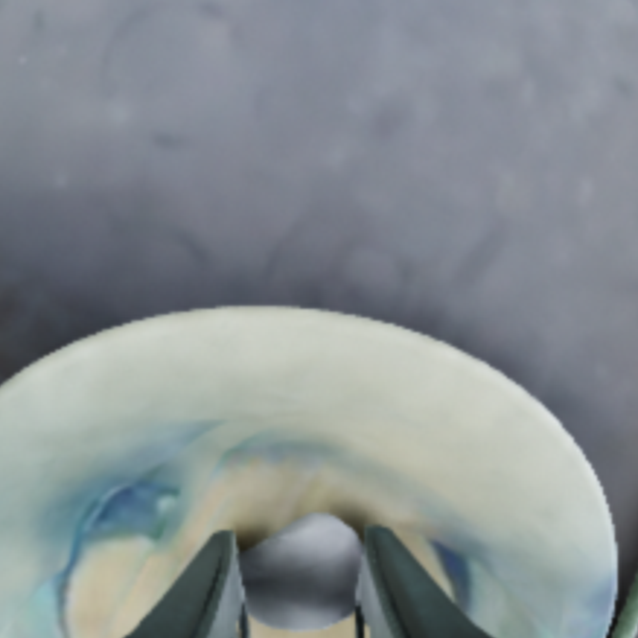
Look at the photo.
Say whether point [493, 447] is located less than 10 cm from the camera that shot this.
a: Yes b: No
a: Yes

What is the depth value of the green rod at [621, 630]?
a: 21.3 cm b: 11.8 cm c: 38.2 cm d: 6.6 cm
b: 11.8 cm

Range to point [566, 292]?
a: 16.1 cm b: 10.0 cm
b: 10.0 cm

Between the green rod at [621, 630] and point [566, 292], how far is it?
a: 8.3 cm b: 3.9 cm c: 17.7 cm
a: 8.3 cm

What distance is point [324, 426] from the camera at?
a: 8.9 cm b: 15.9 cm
a: 8.9 cm

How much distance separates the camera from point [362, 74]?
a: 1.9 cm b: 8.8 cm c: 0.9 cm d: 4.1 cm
b: 8.8 cm

